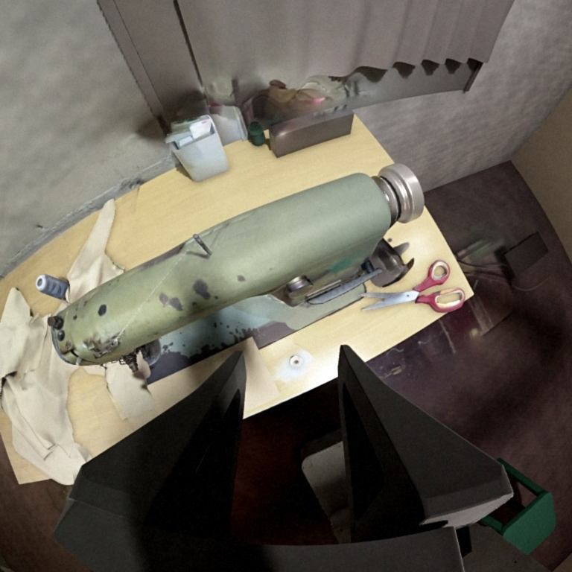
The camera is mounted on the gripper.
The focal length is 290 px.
Compute the depth of point (48,357) in camera coordinates. Answer: Roughly 49.2 centimetres.
Compute the depth of the pink handled scissors located at (390,299) in camera coordinates. Answer: Roughly 51.1 centimetres.
Compute the depth of the white plastic container located at (203,154) in camera coordinates. Answer: Roughly 52.0 centimetres.
Compute the depth of point (455,304) in camera coordinates. Answer: Roughly 50.1 centimetres.
